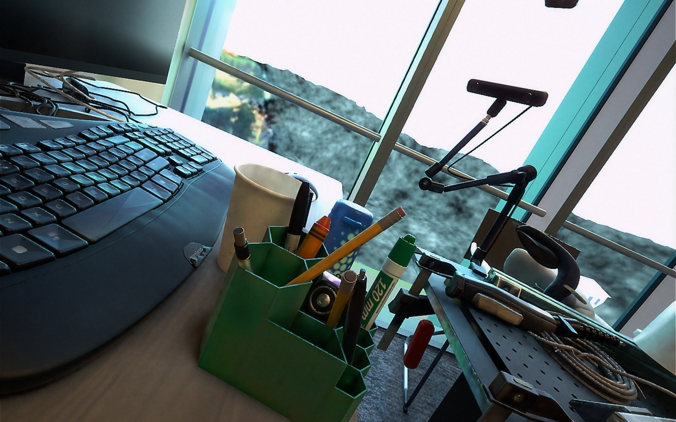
- depth of the spot at pixel (x=122, y=414): 18.0 cm
- nearer to lens (the pencil at (x=339, y=304) / the spot at pixel (x=519, y=403)): the pencil at (x=339, y=304)
- depth separation the spot at pixel (x=128, y=285) to the spot at pixel (x=633, y=355): 27.5 cm
